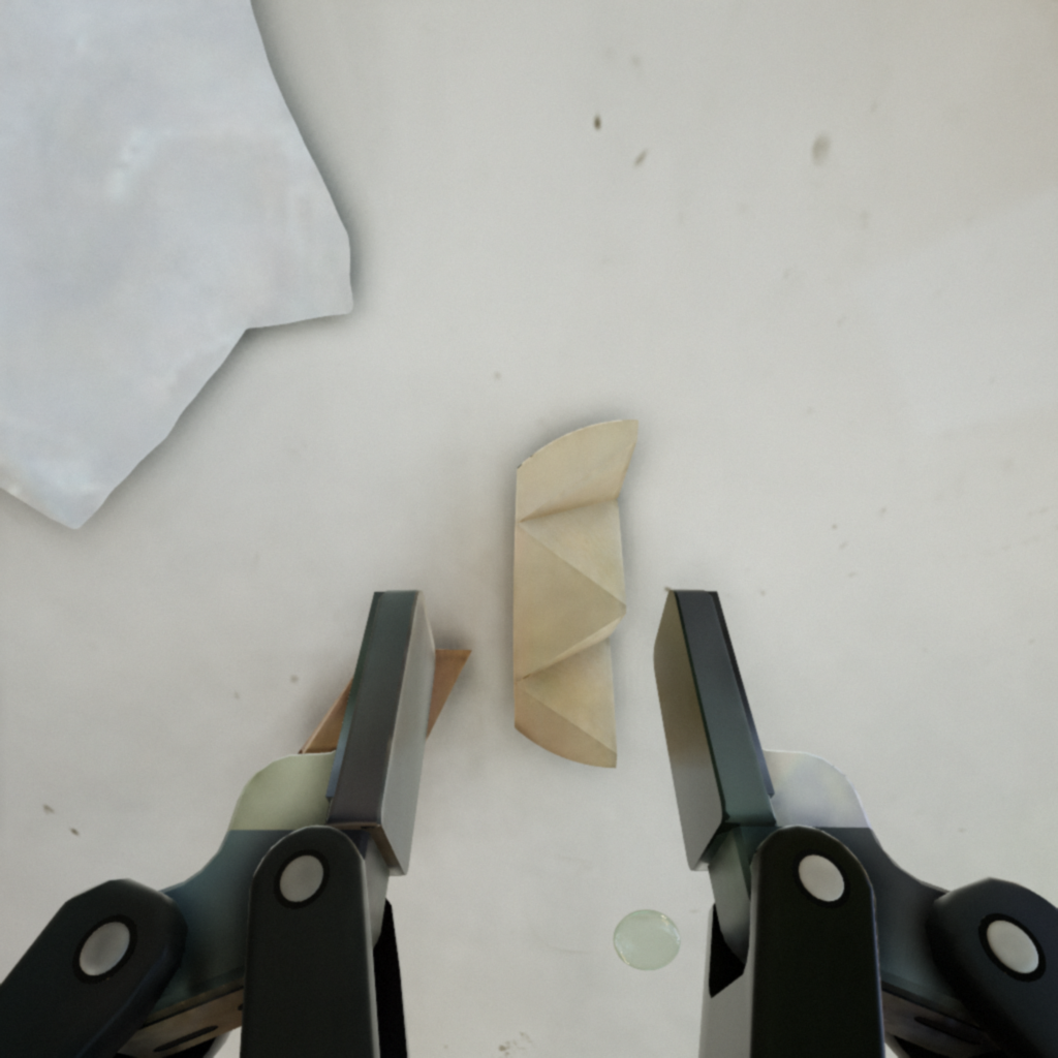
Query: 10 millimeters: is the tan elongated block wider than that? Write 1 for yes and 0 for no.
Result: 1
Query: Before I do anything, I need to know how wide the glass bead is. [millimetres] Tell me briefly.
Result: Looks like 18 millimeters.
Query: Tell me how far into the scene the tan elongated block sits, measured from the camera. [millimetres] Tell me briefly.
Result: Estimated at 120 millimeters.
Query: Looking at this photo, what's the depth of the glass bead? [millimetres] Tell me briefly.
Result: 165 millimeters.
